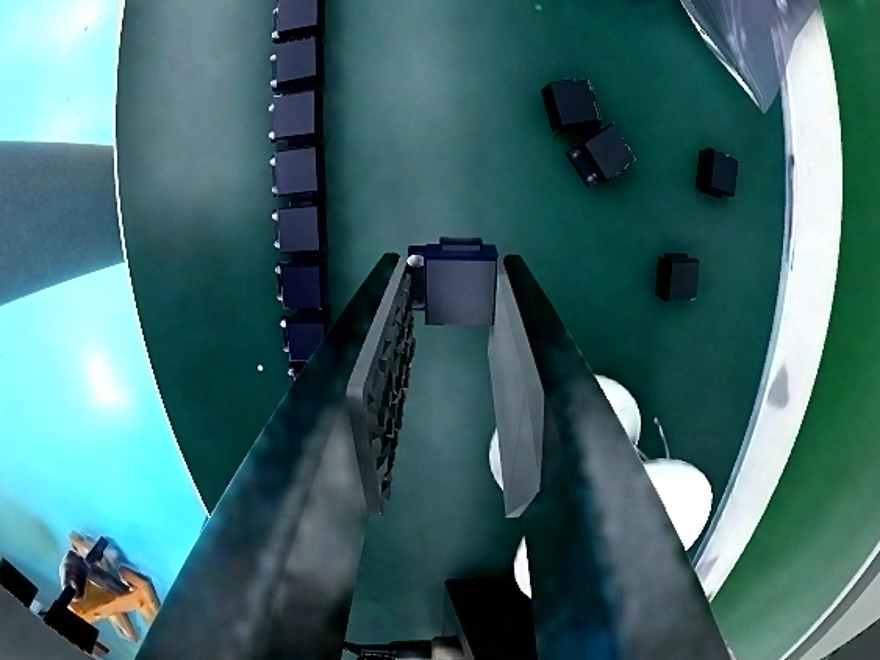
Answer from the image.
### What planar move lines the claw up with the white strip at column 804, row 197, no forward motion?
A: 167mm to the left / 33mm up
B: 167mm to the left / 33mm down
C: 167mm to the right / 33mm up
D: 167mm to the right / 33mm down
C: 167mm to the right / 33mm up

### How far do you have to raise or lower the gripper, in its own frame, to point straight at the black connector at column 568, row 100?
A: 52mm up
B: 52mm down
A: 52mm up

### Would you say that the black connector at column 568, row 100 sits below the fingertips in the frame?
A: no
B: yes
A: no

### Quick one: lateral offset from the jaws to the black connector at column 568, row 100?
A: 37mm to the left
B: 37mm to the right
B: 37mm to the right

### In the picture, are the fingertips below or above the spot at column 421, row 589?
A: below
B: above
B: above

